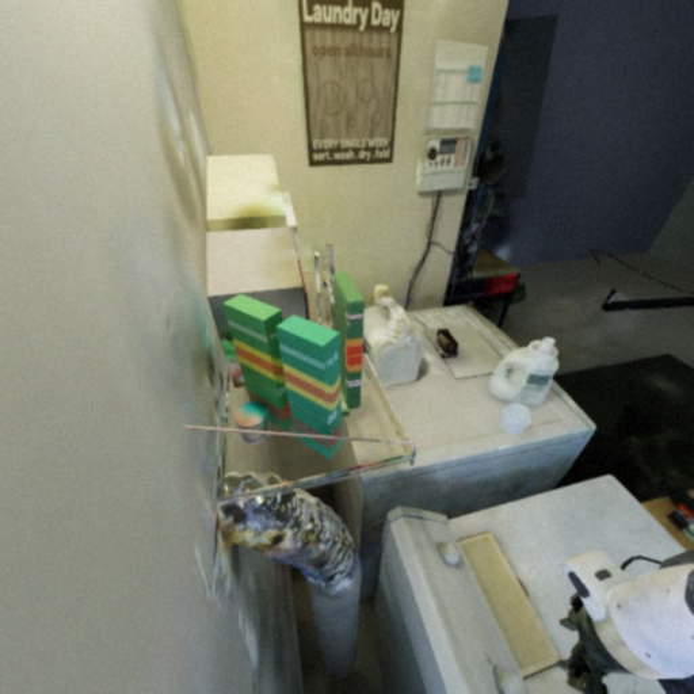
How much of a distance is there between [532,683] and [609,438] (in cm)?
200.4

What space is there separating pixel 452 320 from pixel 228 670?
1175 millimetres

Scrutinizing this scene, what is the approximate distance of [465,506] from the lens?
3.250 ft

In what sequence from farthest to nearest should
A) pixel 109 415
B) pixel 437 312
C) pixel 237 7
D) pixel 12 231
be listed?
pixel 437 312
pixel 237 7
pixel 109 415
pixel 12 231

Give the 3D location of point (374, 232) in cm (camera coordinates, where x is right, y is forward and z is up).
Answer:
(10.6, 119.8, 43.8)

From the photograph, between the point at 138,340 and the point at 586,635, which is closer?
the point at 138,340

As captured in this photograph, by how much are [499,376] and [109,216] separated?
0.94m

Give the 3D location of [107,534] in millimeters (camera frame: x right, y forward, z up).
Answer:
(-147, 193, -116)

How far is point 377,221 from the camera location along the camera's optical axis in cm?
117.5

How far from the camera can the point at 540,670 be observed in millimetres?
553

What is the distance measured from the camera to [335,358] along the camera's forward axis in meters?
0.38

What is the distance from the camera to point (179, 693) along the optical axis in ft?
0.82

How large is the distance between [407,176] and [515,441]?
3.036 ft

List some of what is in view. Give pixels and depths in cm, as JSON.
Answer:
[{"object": "white detergent container", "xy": [541, 357], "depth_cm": 82.1}, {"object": "appliance", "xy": [590, 422], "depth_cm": 87.1}, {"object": "small dark holder", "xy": [441, 346], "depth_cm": 109.7}, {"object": "white cap", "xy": [514, 411], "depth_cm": 86.2}, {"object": "green carton", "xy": [312, 343], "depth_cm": 34.9}]

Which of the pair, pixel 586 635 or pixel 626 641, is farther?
pixel 586 635

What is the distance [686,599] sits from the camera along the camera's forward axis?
1.028 ft

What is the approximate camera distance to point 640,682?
0.54 metres

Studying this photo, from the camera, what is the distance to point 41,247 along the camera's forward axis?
174 millimetres
